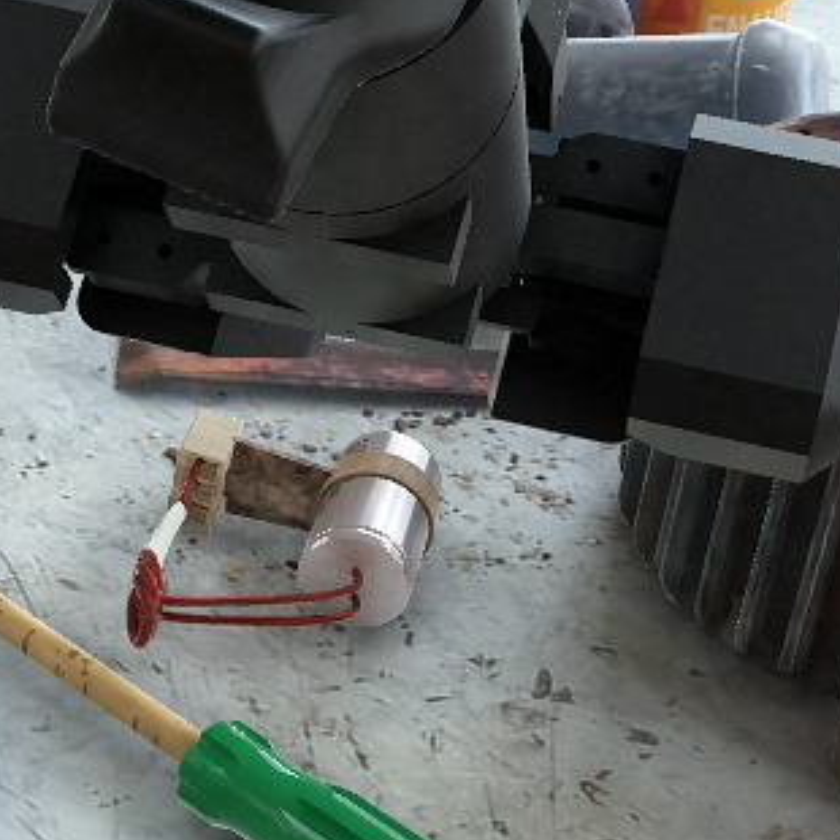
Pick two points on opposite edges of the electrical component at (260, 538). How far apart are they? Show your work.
Physical size ≈ 6.6 cm
Endpoints: (157, 526), (422, 557)
Apparent size = sqrt((422 - 157)^2 + (557 - 526)^2) = 267 px
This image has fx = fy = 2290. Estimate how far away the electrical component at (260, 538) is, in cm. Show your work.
Distance from the camera = focal length * physical size / apparent size = 2290 * 6.6 / 267 = 56.6 cm
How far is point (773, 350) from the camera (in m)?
0.41
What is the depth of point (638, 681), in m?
0.58
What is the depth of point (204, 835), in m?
0.51
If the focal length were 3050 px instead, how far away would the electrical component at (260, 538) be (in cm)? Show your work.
Distance from the camera = focal length * physical size / apparent size = 3050 * 6.6 / 267 = 75.4 cm
